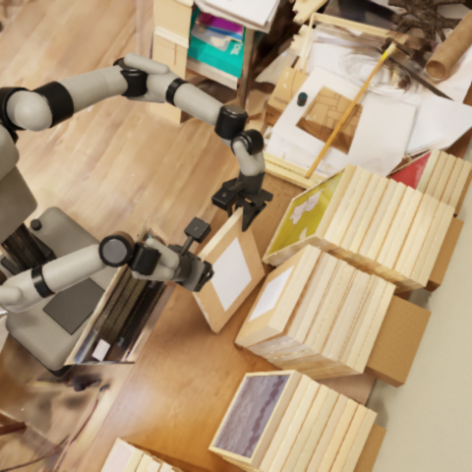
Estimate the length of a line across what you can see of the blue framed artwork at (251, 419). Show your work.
Actual size ≈ 20.9 cm
Opposite edges: (232, 459), (276, 370)
Size in the image = sqrt((276 - 232)^2 + (459 - 370)^2) = 99 px
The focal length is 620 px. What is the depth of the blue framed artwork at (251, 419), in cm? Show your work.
Depth = focal length * actual size / size in the image = 620 * 20.9 / 99 = 130.9 cm
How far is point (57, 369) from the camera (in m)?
2.207
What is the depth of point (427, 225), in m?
1.385
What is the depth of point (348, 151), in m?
1.670
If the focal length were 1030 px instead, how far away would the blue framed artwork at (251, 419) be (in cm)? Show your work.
Depth = focal length * actual size / size in the image = 1030 * 20.9 / 99 = 217.4 cm
